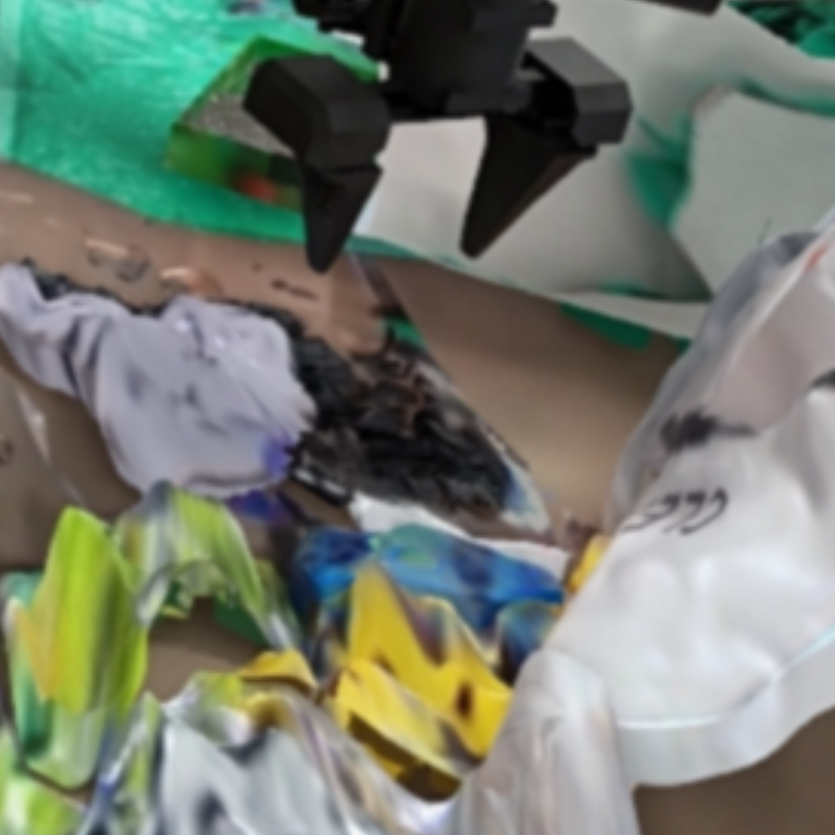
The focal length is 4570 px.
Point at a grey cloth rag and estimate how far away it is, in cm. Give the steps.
Location: (194, 405)
Edges: (21, 368), (314, 422)
Size in the image = sqrt((314 - 21)**2 + (422 - 368)**2) = 298 px
True size ~ 13.9 cm
Distance from the camera = focal length * true size / size in the image = 4570 * 13.9 / 298 = 213.2 cm
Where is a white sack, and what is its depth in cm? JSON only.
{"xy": [802, 561], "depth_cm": 183.6}
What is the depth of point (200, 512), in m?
1.999
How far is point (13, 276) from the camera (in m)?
2.152
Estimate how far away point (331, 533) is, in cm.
202.3
